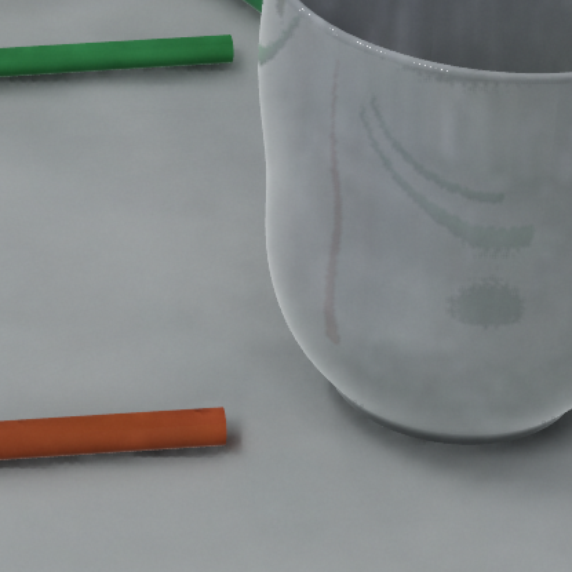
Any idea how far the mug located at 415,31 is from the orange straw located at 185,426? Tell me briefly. I get 10.5 centimeters.
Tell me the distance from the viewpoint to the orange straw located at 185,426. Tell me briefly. Roughly 42.1 centimeters from the viewpoint.
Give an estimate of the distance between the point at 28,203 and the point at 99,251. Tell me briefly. Approximately 2.9 centimeters.
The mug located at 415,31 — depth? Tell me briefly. It's about 45.4 centimeters away.
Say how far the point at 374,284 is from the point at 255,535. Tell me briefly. Somewhere around 5.6 centimeters.
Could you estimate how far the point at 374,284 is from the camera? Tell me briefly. Close to 39.7 centimeters.
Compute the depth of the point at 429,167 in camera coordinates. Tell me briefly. 37.5 centimeters.
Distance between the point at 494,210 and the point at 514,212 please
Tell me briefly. It comes to 0.4 centimeters.
